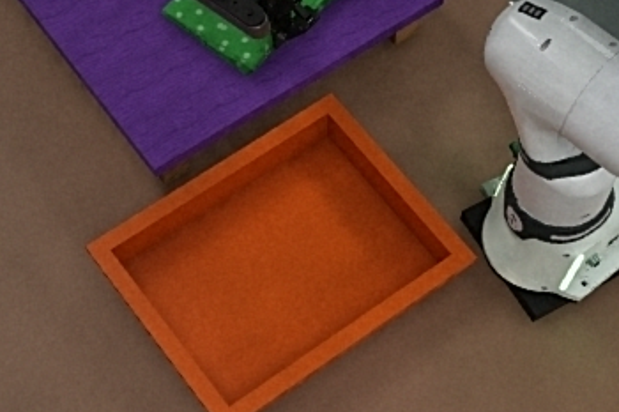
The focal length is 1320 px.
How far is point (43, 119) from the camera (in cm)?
175.0
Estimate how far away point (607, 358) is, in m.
1.61
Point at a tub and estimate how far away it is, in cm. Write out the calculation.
Location: (250, 331)
Opposite edges: (155, 341), (400, 171)
Span in the image = √((400 − 155)² + (341 − 171)²) = 298 px
Physical span ≈ 37.4 cm
Depth = focal length × physical span ÷ span in the image = 1320 × 37.4 ÷ 298 = 165.7 cm
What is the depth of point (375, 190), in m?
1.70
